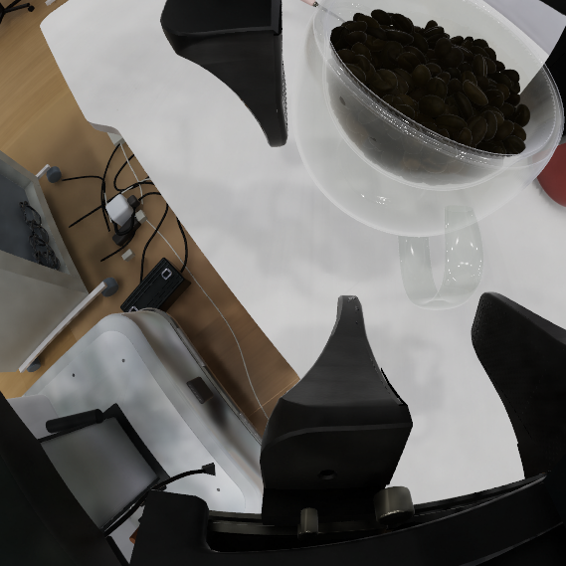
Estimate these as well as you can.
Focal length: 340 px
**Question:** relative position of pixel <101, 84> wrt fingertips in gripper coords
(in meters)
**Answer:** left 0.285 m, up 0.139 m, forward 0.295 m

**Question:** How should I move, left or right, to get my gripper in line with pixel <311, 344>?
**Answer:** left

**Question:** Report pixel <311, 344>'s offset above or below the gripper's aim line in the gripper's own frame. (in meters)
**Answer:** down 0.101 m

